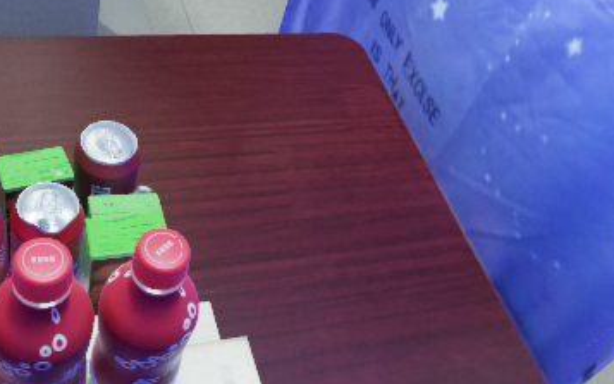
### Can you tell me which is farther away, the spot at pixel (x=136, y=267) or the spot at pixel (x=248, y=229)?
The spot at pixel (x=248, y=229)

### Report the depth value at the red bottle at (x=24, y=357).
0.386m

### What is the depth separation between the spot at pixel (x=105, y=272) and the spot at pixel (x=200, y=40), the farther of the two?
0.421m

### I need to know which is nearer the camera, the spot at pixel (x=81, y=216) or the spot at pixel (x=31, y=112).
The spot at pixel (x=81, y=216)

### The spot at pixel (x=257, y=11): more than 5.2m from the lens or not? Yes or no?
No

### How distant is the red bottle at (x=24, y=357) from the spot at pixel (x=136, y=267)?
0.076m

